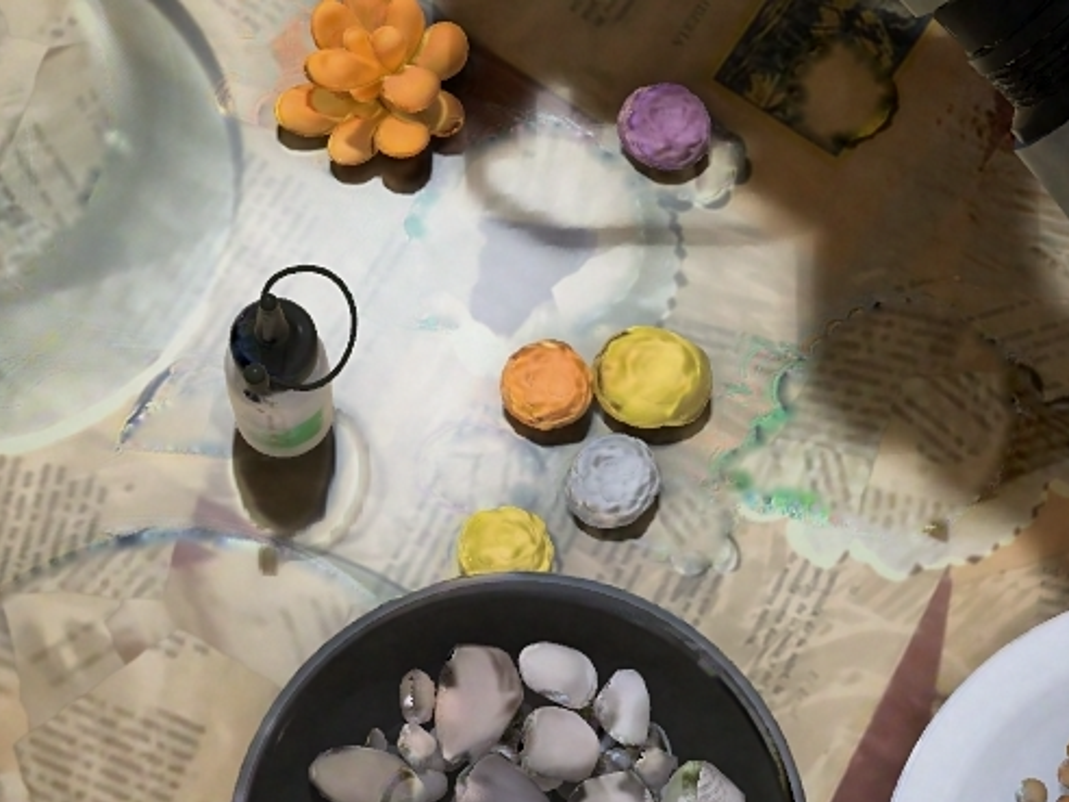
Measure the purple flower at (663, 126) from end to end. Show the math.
Physical span ~ 2.7 cm
Opposite edges: (617, 126), (710, 126)
Span in the image = 710 - 617 = 93 px
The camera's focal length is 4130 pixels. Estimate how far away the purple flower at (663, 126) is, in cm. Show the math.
Depth = focal length * physical span / span in the image = 4130 * 2.7 / 93 = 119.9 cm
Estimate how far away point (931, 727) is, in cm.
113.0
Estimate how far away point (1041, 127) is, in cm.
100.3
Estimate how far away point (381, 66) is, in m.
1.173
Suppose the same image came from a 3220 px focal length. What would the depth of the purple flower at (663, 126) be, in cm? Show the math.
Depth = focal length * physical span / span in the image = 3220 * 2.7 / 93 = 93.5 cm
